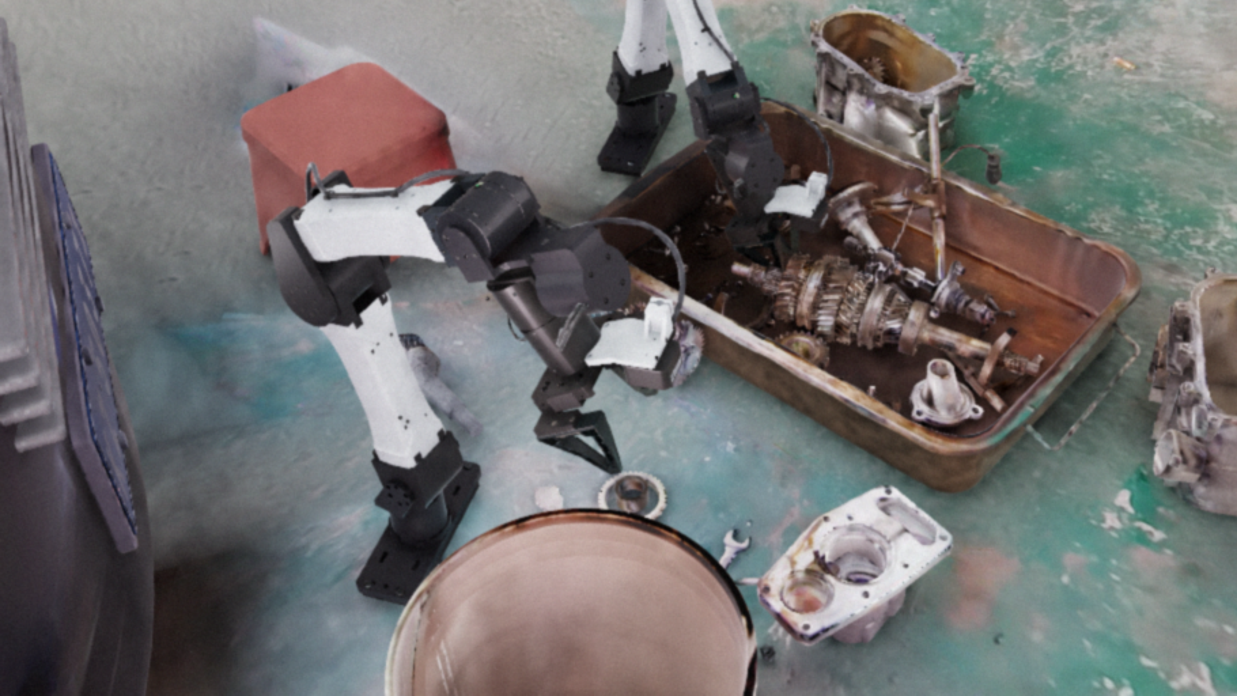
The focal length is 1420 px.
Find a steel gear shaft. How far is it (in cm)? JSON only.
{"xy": [847, 294], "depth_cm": 179.4}
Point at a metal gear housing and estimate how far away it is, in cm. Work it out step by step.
Position in the image: (824, 581)
Opposite edges: (808, 527), (898, 610)
Span in the image = sqrt((898 - 808)**2 + (610 - 527)**2) = 122 px
Physical span ~ 13.4 cm
Distance from the camera = focal length * physical span / span in the image = 1420 * 13.4 / 122 = 156.0 cm
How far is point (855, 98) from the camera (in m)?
2.162
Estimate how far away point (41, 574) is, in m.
1.090
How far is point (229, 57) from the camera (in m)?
2.399
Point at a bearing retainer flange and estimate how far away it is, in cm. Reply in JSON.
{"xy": [937, 407], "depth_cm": 174.1}
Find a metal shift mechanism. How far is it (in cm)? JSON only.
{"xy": [920, 193], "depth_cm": 190.4}
